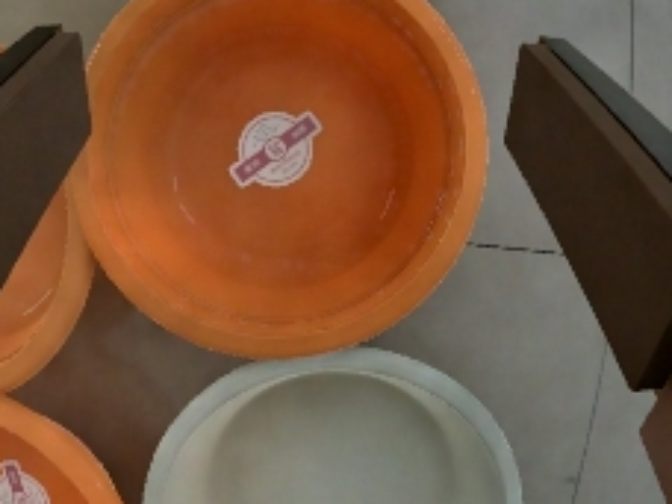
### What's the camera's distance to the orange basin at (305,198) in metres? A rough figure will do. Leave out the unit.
0.55

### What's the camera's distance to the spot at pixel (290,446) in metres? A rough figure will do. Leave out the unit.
0.56

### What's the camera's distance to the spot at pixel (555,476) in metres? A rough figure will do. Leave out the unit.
0.58

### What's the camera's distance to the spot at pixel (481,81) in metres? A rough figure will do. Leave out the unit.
0.55

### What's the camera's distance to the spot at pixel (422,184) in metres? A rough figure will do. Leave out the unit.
0.50

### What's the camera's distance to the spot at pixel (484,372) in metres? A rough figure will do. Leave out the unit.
0.57

